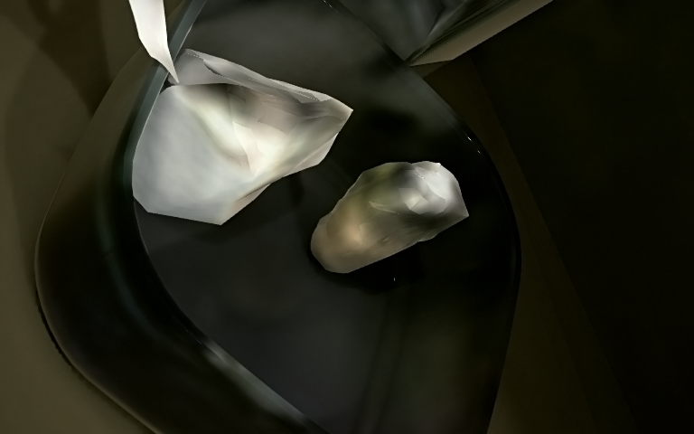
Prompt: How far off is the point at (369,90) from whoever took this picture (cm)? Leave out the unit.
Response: 47.0

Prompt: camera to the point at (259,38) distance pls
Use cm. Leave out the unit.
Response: 46.1

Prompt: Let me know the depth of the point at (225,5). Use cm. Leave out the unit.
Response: 44.2

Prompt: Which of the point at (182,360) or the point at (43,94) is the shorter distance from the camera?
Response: point at (182,360)

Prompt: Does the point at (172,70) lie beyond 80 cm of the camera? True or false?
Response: False

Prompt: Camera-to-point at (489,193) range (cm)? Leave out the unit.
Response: 47.7

